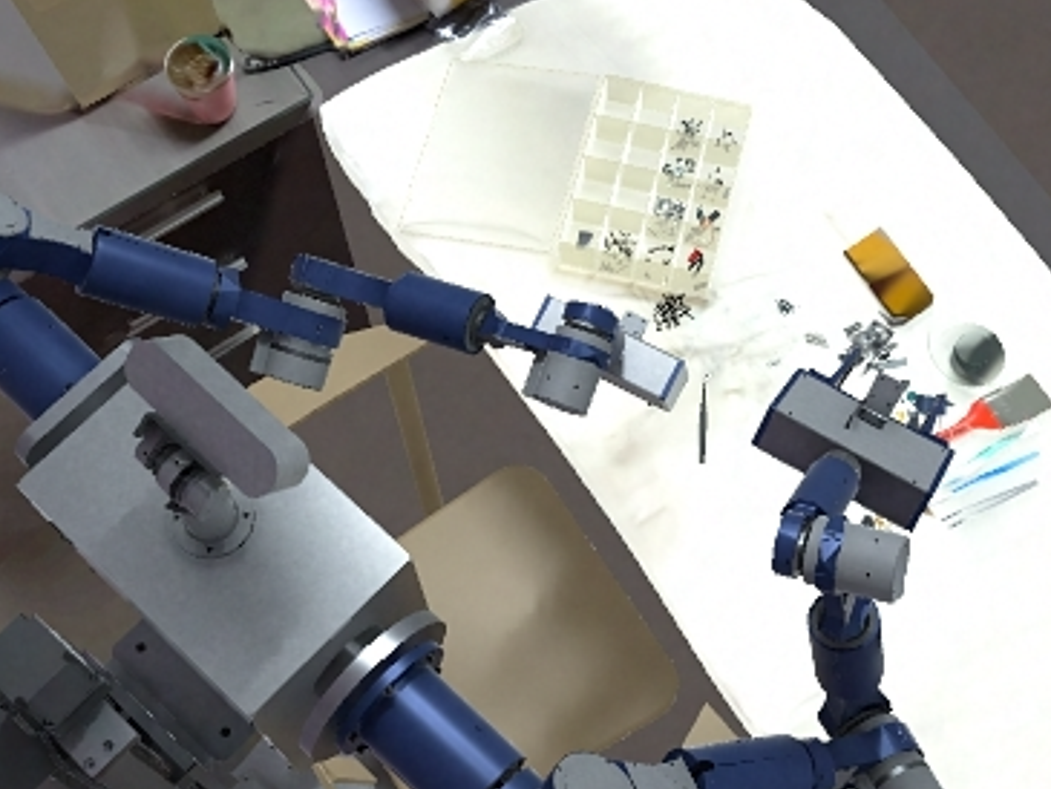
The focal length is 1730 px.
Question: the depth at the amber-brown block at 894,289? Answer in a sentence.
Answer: The z-distance from the camera to the amber-brown block at 894,289 is 2.02 metres.

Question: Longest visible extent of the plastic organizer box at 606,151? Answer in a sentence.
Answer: The object referred to as the plastic organizer box at 606,151 is roughly 0.39 metres long.

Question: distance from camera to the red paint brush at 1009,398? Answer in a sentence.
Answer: The depth at the red paint brush at 1009,398 is 1.99 metres.

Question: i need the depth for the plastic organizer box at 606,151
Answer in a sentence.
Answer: The plastic organizer box at 606,151 sits 2.11 metres from the camera.

